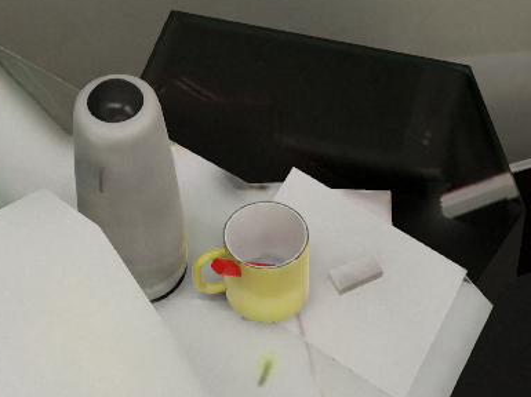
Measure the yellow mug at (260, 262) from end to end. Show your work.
Actual span ≈ 11.7 cm
Endpoints: (233, 308), (293, 208)
Span in pixels = √((293 − 233)² + (308 − 208)²) = 117 px
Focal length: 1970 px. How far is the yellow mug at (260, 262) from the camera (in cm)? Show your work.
Distance from the camera = focal length × actual span ÷ span in pixels = 1970 × 11.7 ÷ 117 = 197.0 cm
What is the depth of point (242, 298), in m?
1.905
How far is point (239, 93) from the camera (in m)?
2.352
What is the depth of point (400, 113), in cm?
231.0
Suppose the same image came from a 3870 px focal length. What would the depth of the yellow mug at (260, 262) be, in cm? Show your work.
Distance from the camera = focal length × actual span ÷ span in pixels = 3870 × 11.7 ÷ 117 = 387.0 cm
